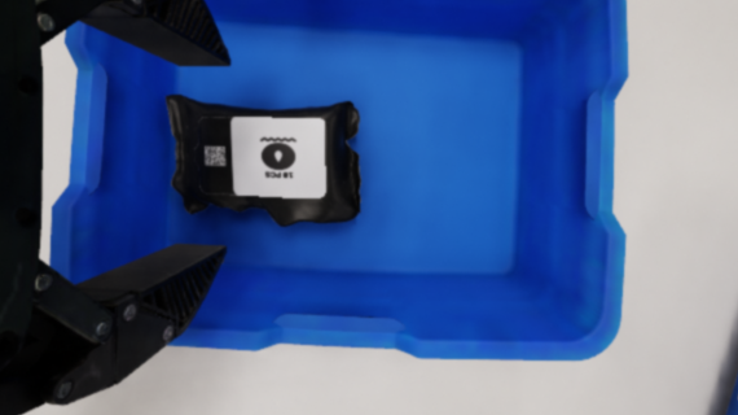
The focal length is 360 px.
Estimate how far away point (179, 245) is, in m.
0.171
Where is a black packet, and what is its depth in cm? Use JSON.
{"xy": [290, 162], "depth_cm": 24.2}
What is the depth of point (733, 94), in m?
0.293
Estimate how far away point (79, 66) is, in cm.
20.8
